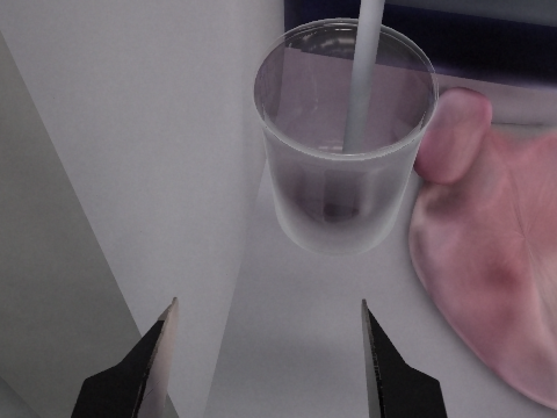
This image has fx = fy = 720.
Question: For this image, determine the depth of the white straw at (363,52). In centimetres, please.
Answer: 35.4

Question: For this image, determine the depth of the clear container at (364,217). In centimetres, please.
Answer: 40.5

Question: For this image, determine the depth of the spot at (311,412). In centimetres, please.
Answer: 39.6

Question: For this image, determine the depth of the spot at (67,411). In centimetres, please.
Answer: 37.4

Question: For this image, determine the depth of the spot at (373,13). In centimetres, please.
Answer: 33.7

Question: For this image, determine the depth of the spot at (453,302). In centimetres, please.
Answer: 41.4

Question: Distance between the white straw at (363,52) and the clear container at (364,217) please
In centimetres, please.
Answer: 9.7

